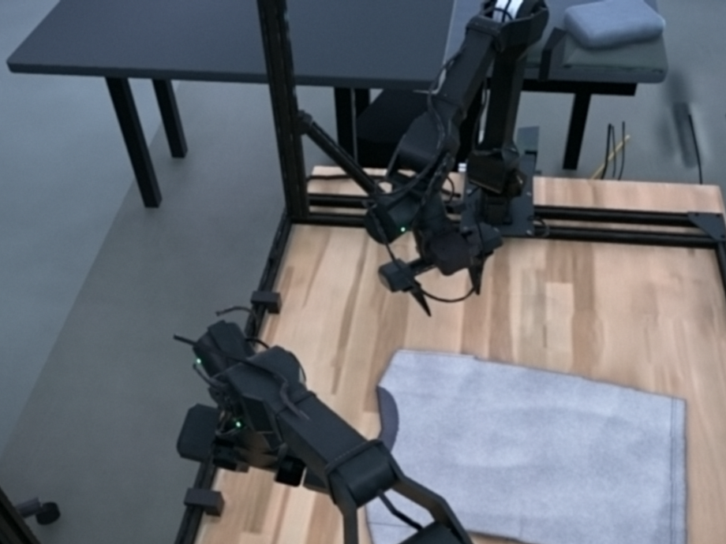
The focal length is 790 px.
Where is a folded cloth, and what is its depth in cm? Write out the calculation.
Pixel: (589, 27)
Edges: (569, 30), (658, 14)
Span in pixels = sqrt((658 - 569)^2 + (30 - 14)^2) = 90 px
Real span: about 20.3 cm
Depth = focal length * real span / span in pixels = 790 * 20.3 / 90 = 178.2 cm
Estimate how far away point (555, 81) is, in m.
1.848
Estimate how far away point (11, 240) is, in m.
2.639
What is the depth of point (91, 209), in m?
2.729
